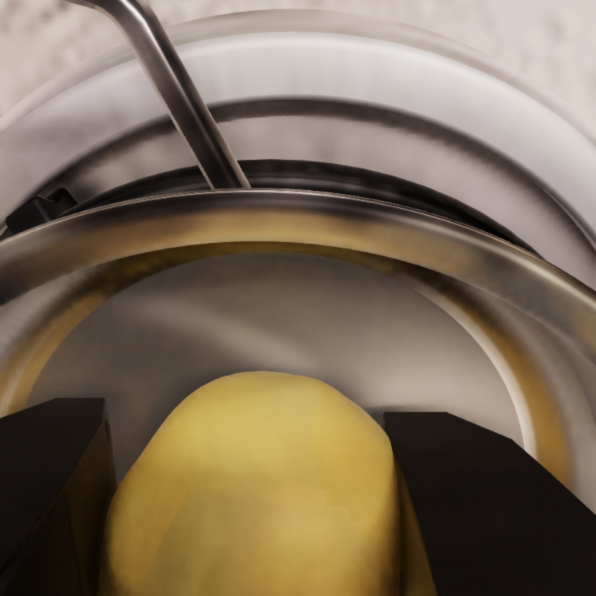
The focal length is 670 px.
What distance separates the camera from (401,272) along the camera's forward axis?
84 millimetres

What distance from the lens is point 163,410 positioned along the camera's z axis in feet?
0.294

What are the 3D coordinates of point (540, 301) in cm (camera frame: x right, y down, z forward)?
(2.0, 0.0, 5.5)

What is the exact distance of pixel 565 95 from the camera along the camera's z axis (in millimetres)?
96

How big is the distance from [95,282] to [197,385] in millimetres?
19

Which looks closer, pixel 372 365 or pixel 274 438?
pixel 274 438

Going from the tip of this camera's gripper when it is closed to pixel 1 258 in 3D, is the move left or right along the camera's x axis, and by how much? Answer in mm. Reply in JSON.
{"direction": "left", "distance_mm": 18}

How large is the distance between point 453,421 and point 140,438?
1.67 inches

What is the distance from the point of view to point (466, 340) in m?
0.087

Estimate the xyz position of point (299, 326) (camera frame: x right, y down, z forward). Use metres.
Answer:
(0.000, 0.004, 0.086)

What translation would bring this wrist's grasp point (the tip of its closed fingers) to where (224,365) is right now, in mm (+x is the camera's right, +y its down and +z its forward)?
(-4, -13, 6)

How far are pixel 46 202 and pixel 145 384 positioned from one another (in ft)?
0.088

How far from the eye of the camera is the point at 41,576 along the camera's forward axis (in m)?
0.053

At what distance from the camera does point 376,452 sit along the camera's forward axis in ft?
0.213

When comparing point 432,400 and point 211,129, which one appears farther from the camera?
point 432,400

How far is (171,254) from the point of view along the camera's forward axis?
83 mm

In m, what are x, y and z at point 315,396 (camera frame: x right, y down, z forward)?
(0.002, 0.010, 0.065)

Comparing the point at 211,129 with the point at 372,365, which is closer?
the point at 211,129

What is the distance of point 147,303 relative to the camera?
85mm

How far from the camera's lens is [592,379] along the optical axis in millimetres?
72

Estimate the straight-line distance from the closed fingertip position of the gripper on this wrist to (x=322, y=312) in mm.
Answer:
22

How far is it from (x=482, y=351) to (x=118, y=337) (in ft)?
0.156

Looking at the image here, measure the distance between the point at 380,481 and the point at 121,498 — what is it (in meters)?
0.026

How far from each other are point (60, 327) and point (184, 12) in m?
0.046
